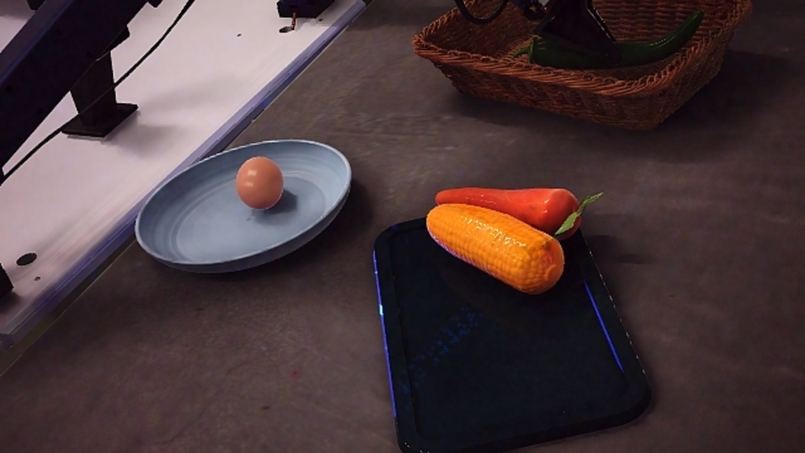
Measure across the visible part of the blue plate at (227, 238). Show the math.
Actual size: about 19.8 cm
Edges: (138, 242), (351, 171)
Apparent size = sqrt((351 - 138)^2 + (242 - 171)^2) = 225 px
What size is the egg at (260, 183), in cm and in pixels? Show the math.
Actual size: about 4.8 cm
Edges: (260, 157), (260, 210)
Apparent size = 210 - 157 = 53 px
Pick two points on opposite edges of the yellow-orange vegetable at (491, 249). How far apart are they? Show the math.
Actual size: about 4.6 cm
Edges: (481, 270), (509, 215)
Apparent size = sqrt((509 - 481)^2 + (270 - 215)^2) = 62 px
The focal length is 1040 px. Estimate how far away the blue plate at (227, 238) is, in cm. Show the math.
Distance = focal length * actual size / apparent size = 1040 * 19.8 / 225 = 91.5 cm
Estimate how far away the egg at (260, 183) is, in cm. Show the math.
Distance = focal length * actual size / apparent size = 1040 * 4.8 / 53 = 94.2 cm
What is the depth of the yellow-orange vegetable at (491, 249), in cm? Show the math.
Distance = focal length * actual size / apparent size = 1040 * 4.6 / 62 = 77.2 cm
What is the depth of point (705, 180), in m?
0.84
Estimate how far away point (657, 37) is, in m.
1.02
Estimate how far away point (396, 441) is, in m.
0.67
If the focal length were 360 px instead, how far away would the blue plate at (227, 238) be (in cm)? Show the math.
Distance = focal length * actual size / apparent size = 360 * 19.8 / 225 = 31.7 cm
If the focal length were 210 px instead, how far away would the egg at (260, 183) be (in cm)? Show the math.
Distance = focal length * actual size / apparent size = 210 * 4.8 / 53 = 19.0 cm
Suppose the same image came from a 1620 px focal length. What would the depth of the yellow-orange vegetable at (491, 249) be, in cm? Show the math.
Distance = focal length * actual size / apparent size = 1620 * 4.6 / 62 = 120.2 cm
